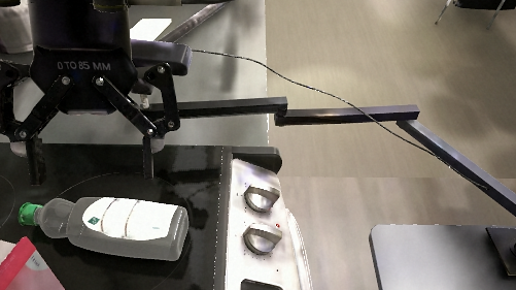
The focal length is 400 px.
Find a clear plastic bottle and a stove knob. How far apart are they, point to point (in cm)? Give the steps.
Clear plastic bottle: at (90, 217), depth ~ 54.8 cm
Stove knob: at (254, 235), depth ~ 60.0 cm
Difference in the image plane ~ 22.3 cm
Depth difference = 60.0 - 54.8 = 5.2 cm
Straight-line distance = sqrt(difference in the image plane**2 + depth difference**2) = sqrt(22.3**2 + 5.2**2) = 22.9 cm
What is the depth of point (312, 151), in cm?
205.2
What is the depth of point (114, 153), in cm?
70.0
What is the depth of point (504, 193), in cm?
62.6
